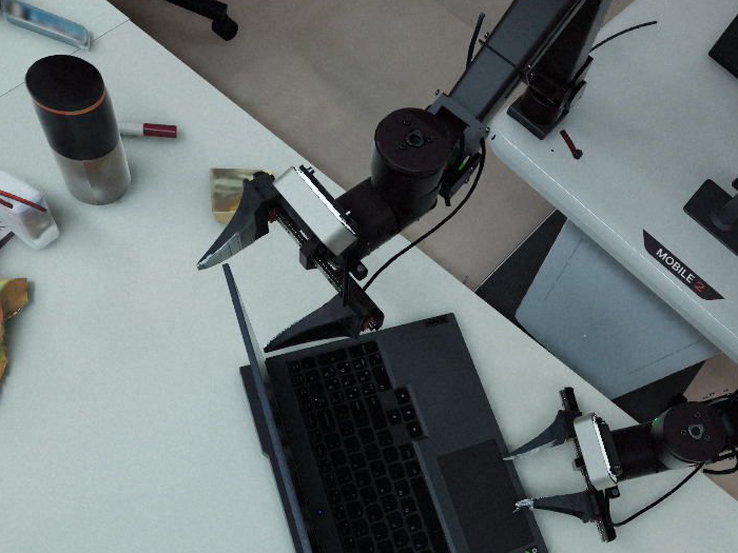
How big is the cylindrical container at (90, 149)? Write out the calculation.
Real span ~ 18.1 cm
Edges: (53, 54), (112, 203)
Span in pixels = sqrt((112 - 53)**2 + (203 - 54)**2) = 160 px
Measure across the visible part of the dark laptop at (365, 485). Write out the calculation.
Real span ~ 25.6 cm
Edges: (282, 509), (506, 446)
Span in pixels = sqrt((506 - 282)**2 + (509 - 446)**2) = 233 px
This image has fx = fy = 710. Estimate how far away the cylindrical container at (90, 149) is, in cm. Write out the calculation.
Distance = focal length * real span / span in pixels = 710 * 18.1 / 160 = 80.3 cm
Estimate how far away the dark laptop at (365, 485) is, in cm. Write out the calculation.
Distance = focal length * real span / span in pixels = 710 * 25.6 / 233 = 78.0 cm
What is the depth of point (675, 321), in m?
1.28
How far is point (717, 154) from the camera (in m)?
1.12
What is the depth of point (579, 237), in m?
1.30
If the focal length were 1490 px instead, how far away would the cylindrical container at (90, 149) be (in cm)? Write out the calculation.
Distance = focal length * real span / span in pixels = 1490 * 18.1 / 160 = 168.6 cm
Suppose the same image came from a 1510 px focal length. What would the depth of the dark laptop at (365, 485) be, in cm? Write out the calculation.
Distance = focal length * real span / span in pixels = 1510 * 25.6 / 233 = 165.9 cm
